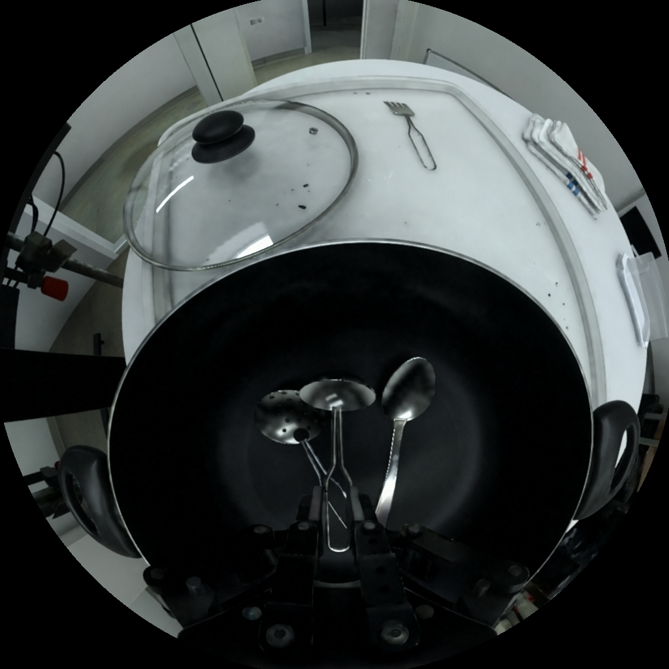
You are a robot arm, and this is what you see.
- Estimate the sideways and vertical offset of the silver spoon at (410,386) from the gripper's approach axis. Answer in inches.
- 2.0 in right; 2.7 in up
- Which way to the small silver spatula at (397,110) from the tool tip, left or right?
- right
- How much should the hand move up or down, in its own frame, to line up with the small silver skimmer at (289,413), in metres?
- 0.048 m up
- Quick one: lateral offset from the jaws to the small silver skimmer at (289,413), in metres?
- 0.033 m left
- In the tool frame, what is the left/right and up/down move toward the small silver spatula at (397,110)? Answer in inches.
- 3.0 in right; 15.0 in up
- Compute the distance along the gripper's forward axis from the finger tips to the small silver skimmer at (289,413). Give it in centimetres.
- approximately 3.4 cm
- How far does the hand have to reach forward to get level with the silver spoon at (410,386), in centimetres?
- approximately 2.5 cm
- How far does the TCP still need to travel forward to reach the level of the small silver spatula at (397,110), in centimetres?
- approximately 3.2 cm
